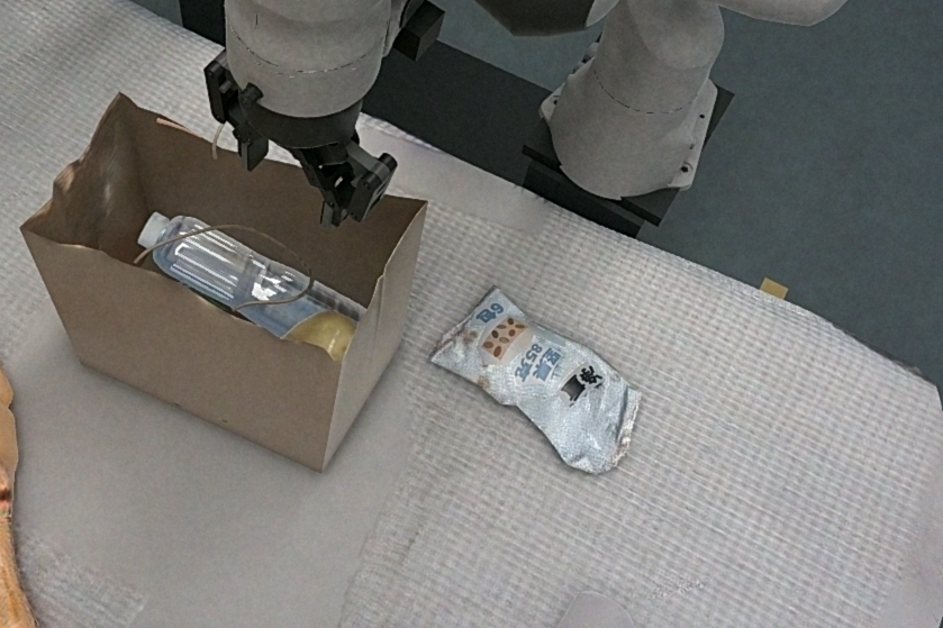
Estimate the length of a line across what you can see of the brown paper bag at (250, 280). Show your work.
Actual size ≈ 34.1 cm
Endpoints: (53, 190), (397, 348)
Size in the image = √((397 − 53)² + (348 − 190)²) = 379 px
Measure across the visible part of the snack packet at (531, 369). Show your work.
Actual size ≈ 19.7 cm
Endpoints: (465, 320), (629, 443)
Size in the image = √((629 − 465)² + (443 − 320)²) = 205 px
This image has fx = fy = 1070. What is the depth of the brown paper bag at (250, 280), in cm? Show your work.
Depth = focal length × actual size ÷ size in the image = 1070 × 34.1 ÷ 379 = 96.3 cm
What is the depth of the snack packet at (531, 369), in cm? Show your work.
Depth = focal length × actual size ÷ size in the image = 1070 × 19.7 ÷ 205 = 102.8 cm
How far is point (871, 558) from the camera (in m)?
0.992
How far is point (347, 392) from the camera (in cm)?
89.8
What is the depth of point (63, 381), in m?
1.045
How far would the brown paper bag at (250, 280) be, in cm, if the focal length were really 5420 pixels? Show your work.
Depth = focal length × actual size ÷ size in the image = 5420 × 34.1 ÷ 379 = 487.7 cm
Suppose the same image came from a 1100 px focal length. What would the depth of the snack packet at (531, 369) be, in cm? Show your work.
Depth = focal length × actual size ÷ size in the image = 1100 × 19.7 ÷ 205 = 105.7 cm
